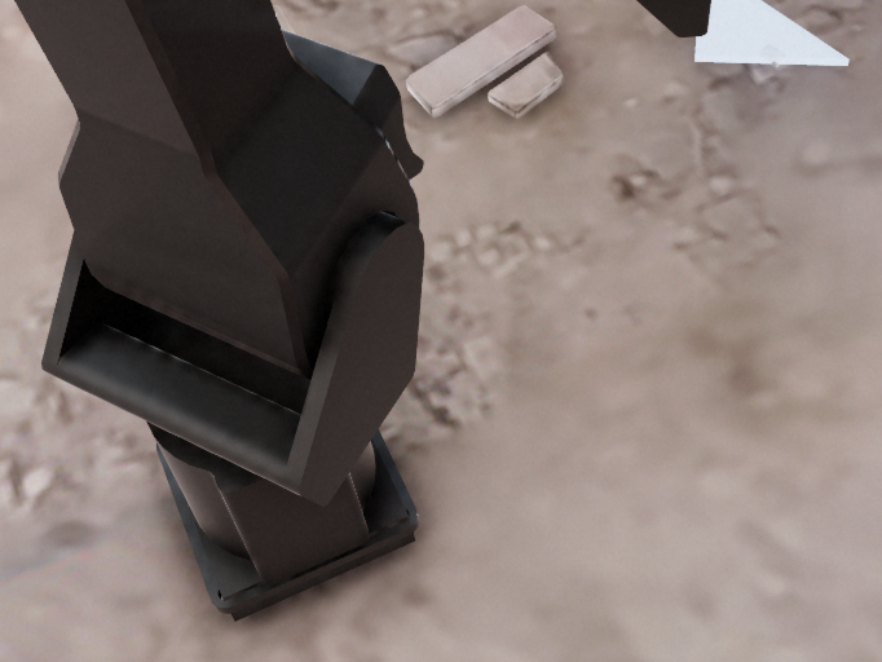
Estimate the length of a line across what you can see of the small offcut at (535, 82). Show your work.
Actual span ≈ 2.7 cm
Edge pixels: (499, 108), (558, 67)
Span in the image = √((558 - 499)² + (108 - 67)²) = 72 px
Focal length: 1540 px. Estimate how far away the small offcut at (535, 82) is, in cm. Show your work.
Depth = focal length · actual span / span in the image = 1540 · 2.7 / 72 = 57.8 cm
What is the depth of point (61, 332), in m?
0.405
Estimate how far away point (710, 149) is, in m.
0.553
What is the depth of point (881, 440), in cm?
47.7
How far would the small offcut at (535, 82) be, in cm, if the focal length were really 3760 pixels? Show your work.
Depth = focal length · actual span / span in the image = 3760 · 2.7 / 72 = 141.0 cm
